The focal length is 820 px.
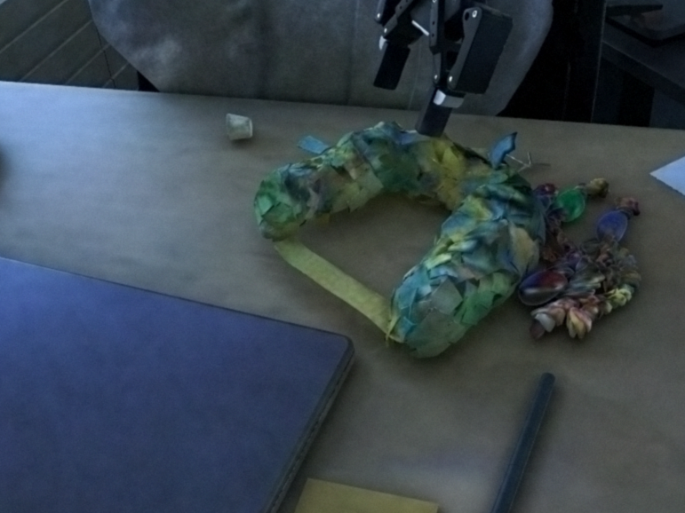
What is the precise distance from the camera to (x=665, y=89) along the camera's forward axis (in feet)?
2.710

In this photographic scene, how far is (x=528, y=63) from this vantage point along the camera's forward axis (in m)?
0.779

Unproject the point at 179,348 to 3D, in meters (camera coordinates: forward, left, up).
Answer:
(0.554, 0.109, -0.061)

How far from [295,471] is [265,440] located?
26mm

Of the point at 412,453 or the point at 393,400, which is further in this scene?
the point at 393,400

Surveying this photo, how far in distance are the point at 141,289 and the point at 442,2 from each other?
0.300m

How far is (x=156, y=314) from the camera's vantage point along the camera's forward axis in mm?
581

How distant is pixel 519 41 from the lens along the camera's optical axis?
0.756 meters

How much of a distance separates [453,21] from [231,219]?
24.4 centimetres

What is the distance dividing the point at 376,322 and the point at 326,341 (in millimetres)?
36

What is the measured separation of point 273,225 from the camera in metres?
0.606

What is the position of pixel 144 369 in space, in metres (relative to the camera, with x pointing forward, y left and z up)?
(0.542, 0.129, -0.074)

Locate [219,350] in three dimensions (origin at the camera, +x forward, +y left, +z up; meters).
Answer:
(0.549, 0.081, -0.062)

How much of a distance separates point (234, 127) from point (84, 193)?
0.476 feet

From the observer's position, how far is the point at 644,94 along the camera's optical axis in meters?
0.994

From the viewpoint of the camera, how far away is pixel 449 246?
58.2cm

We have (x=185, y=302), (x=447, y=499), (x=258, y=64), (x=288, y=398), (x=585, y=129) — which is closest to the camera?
(x=447, y=499)

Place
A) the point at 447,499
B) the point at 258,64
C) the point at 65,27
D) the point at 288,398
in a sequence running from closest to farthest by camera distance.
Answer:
the point at 447,499 < the point at 288,398 < the point at 258,64 < the point at 65,27

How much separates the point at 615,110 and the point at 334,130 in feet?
1.368

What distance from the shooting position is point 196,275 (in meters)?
0.636

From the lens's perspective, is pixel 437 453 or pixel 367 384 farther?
pixel 367 384

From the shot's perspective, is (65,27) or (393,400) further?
(65,27)

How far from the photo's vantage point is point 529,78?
2.597 feet
